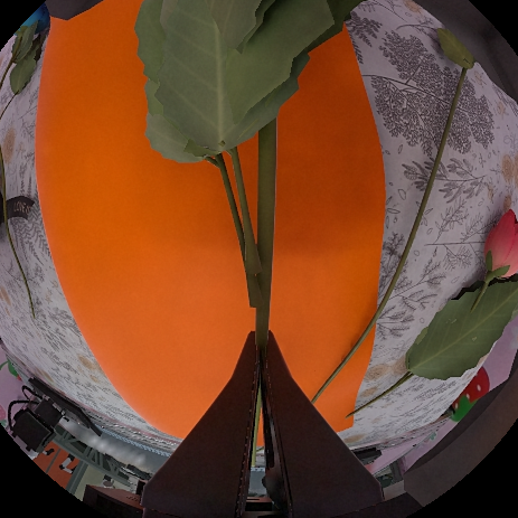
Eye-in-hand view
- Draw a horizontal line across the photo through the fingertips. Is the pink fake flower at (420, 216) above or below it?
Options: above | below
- above
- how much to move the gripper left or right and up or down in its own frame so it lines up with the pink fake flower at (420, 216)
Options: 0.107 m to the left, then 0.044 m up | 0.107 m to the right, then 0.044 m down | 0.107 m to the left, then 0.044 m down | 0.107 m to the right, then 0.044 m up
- 0.107 m to the right, then 0.044 m up
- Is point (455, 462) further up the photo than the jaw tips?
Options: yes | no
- no
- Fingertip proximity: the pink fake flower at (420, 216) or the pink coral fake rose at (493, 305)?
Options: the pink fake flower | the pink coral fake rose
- the pink fake flower
